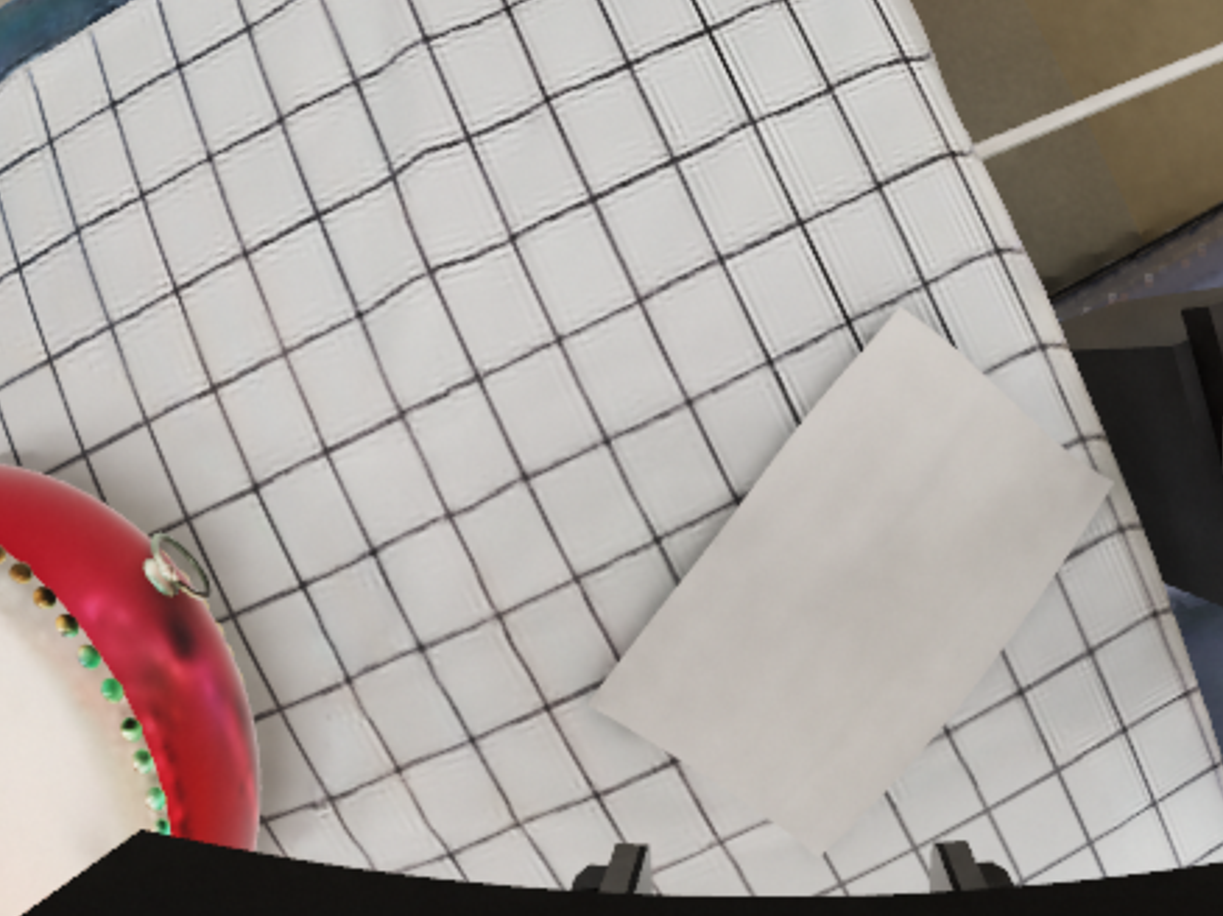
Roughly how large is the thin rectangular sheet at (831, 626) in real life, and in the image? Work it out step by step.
Real size ≈ 21.6 cm
Opposite edges: (714, 781), (1007, 397)
Apparent size = sqrt((1007 - 714)^2 + (781 - 397)^2) = 483 px
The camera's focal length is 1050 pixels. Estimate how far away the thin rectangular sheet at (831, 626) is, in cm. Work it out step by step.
Depth = focal length * real size / apparent size = 1050 * 21.6 / 483 = 47.0 cm
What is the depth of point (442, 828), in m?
0.417
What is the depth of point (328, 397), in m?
0.423
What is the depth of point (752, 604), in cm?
43.7
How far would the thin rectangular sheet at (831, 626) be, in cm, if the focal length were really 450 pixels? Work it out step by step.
Depth = focal length * real size / apparent size = 450 * 21.6 / 483 = 20.1 cm
